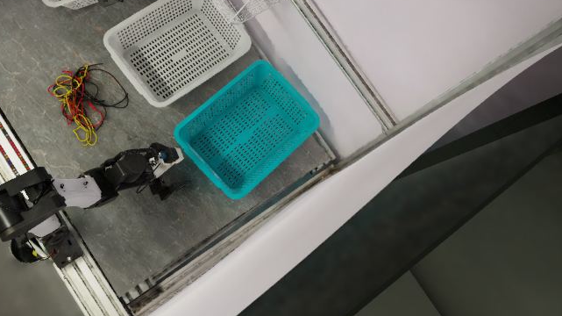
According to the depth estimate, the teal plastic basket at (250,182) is 1.34m from the camera.
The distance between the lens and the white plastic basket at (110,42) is 1.33m.
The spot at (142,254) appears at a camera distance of 1.32m.
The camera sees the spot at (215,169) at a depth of 1.40m.
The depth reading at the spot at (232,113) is 1.45m.
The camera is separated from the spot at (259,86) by 1.48m.
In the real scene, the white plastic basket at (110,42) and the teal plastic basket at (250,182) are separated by 0.54m, point to point.
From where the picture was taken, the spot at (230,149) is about 1.43m away.
